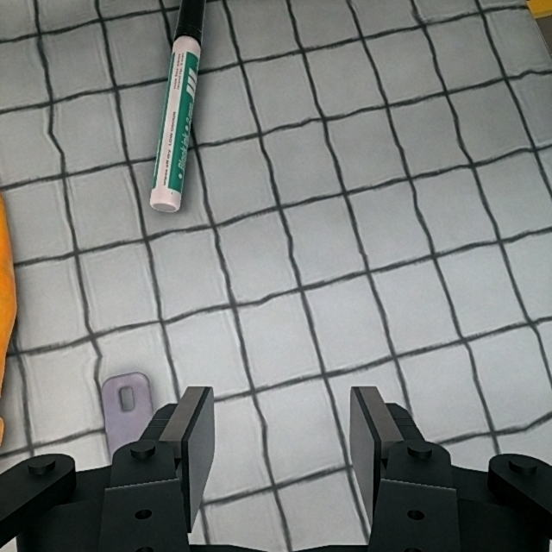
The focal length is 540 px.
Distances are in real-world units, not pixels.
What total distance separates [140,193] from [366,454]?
220 mm

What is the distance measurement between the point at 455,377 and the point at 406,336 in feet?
0.11

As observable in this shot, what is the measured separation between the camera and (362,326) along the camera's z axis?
0.29 meters

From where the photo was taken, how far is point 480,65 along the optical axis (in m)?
0.33

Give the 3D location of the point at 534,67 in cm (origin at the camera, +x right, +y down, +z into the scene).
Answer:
(15.7, -12.6, 32.5)

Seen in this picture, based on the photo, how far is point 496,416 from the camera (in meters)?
0.28

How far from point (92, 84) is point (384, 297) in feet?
0.70

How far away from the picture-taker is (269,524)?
264 millimetres

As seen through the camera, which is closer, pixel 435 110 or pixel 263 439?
pixel 263 439

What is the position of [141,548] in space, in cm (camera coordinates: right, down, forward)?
(-1.8, 3.7, 7.3)

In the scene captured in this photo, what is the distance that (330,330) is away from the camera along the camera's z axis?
287mm

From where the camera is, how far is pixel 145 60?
323mm

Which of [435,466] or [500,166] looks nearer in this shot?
[435,466]

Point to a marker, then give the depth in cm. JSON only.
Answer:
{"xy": [172, 157], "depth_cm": 29.2}

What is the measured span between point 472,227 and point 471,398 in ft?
0.31

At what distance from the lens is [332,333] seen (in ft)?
0.94

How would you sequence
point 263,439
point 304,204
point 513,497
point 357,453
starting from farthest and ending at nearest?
1. point 304,204
2. point 263,439
3. point 357,453
4. point 513,497

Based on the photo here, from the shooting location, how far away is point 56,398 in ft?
0.91
